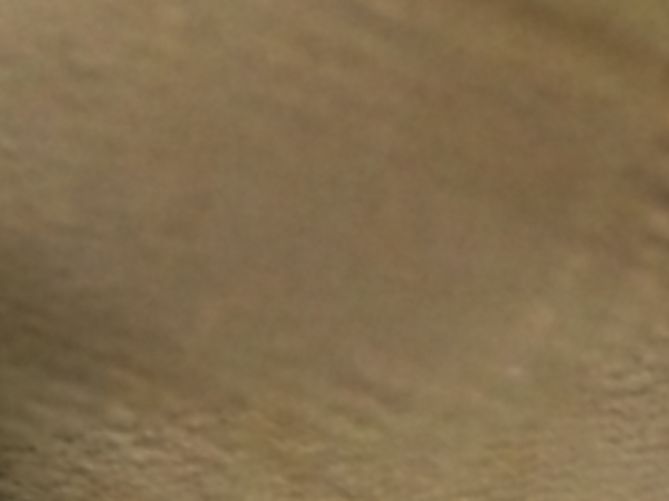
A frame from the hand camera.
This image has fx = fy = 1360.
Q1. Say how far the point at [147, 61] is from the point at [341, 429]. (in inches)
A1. About 1.7 inches

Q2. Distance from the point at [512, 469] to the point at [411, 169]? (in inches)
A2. About 1.4 inches

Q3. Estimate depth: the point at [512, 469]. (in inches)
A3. About 5.5 inches

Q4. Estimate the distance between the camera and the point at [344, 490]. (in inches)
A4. About 5.5 inches

